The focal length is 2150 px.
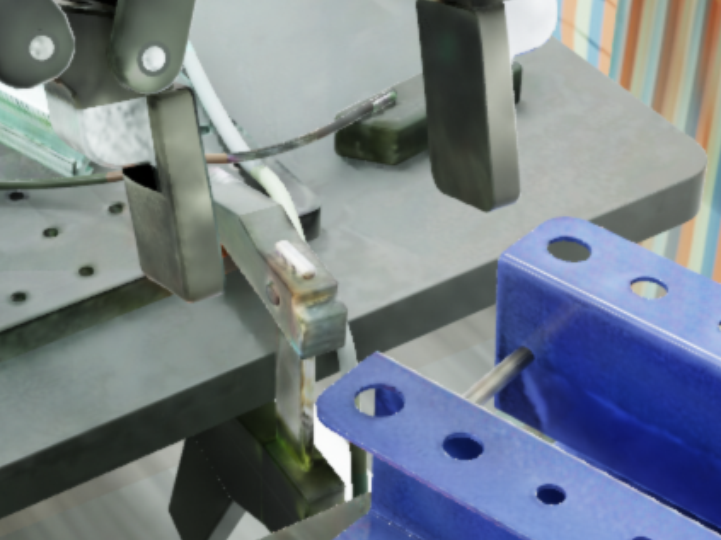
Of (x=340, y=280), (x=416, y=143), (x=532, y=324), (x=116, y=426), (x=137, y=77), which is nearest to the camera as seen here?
(x=137, y=77)

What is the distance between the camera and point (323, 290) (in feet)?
2.198

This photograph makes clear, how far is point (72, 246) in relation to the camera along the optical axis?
733mm

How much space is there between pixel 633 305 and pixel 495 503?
0.072 metres

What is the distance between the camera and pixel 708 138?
165.3 centimetres

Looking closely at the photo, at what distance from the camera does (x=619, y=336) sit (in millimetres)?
467

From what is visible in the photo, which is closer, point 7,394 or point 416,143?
point 7,394

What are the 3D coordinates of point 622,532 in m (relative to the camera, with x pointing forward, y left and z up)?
(0.408, -0.050, -0.050)

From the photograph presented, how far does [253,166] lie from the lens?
755 millimetres

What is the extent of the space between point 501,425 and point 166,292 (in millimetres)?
315

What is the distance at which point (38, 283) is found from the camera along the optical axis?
2.350 ft

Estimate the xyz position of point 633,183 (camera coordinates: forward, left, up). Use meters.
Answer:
(0.790, -0.101, 0.032)

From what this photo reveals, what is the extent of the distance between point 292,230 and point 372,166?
0.365ft

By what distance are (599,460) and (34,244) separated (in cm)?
29.5

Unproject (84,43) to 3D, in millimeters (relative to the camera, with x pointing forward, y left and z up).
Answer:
(342, 44, 36)

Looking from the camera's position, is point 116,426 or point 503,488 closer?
point 503,488

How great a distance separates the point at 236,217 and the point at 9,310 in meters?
0.082

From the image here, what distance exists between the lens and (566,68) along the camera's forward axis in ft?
2.789

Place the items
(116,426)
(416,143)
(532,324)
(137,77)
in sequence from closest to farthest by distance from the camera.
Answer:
1. (137,77)
2. (532,324)
3. (116,426)
4. (416,143)

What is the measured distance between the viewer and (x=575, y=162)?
31.49 inches

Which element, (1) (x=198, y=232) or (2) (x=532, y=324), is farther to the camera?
(2) (x=532, y=324)

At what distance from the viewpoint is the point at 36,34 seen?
0.332m

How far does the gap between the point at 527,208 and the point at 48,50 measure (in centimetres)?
45.7
